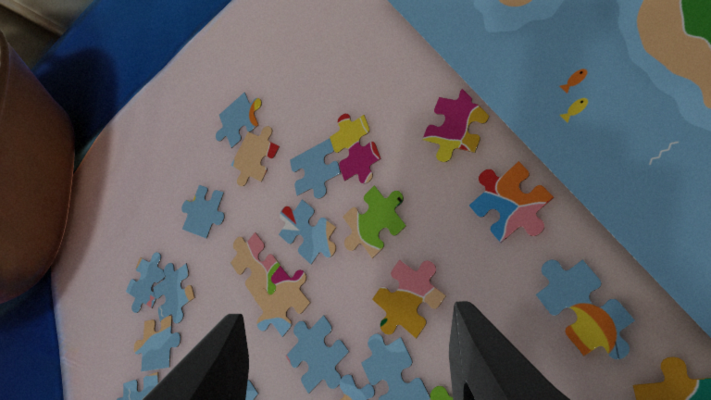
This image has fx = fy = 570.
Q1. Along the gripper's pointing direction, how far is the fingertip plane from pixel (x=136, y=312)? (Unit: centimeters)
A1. 16.5 centimeters

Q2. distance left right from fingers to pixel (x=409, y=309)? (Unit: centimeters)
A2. Right 2.4 centimeters

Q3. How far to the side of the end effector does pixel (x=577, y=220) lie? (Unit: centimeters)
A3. Right 8.6 centimeters

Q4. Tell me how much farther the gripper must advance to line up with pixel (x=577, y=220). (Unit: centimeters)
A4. 9.8 centimeters

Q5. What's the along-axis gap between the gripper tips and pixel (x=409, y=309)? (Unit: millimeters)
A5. 98 millimeters

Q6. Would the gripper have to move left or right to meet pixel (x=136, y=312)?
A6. Left

